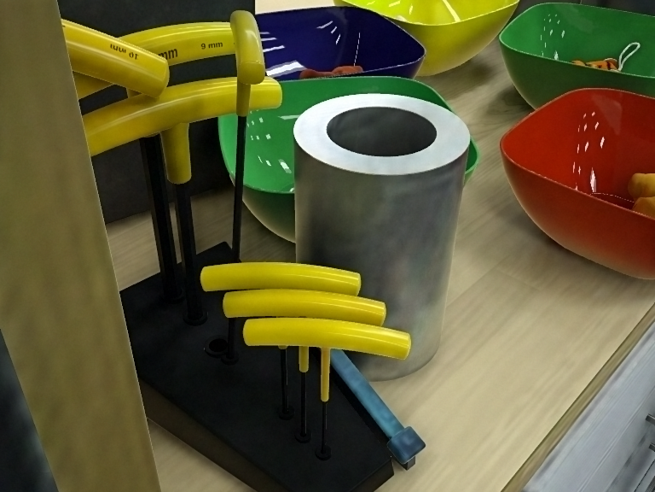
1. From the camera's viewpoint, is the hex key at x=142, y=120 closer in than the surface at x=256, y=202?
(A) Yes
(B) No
A
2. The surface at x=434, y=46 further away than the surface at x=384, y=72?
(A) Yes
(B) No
A
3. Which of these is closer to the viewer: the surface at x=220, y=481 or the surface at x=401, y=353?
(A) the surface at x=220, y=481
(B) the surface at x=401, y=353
B
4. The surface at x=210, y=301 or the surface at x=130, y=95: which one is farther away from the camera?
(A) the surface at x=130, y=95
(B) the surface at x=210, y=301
B
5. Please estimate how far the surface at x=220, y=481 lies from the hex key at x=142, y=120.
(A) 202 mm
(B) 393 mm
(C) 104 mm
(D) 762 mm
A
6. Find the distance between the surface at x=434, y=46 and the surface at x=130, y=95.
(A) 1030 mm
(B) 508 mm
B
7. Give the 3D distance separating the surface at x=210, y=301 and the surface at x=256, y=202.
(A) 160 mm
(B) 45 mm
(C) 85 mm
C
